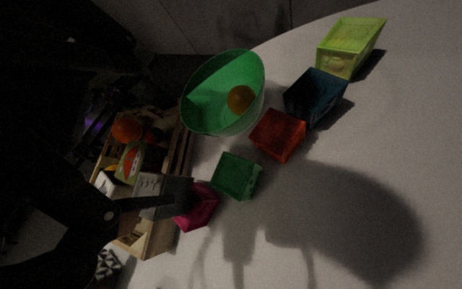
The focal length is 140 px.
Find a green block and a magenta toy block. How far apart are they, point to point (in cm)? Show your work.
Green block: at (242, 178), depth ≈ 18.4 cm
Magenta toy block: at (198, 197), depth ≈ 19.9 cm
Difference in the image plane ≈ 7.1 cm
Depth difference = 19.9 - 18.4 = 1.5 cm
Distance = √(difference in the image plane² + depth difference²) = √(7.1² + 1.5²) = 7.3 cm
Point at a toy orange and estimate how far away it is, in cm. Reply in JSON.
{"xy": [128, 131], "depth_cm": 36.2}
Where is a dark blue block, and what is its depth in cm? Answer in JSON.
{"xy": [315, 94], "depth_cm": 17.5}
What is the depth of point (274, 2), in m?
0.858
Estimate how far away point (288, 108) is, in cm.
22.1
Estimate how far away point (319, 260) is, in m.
0.163
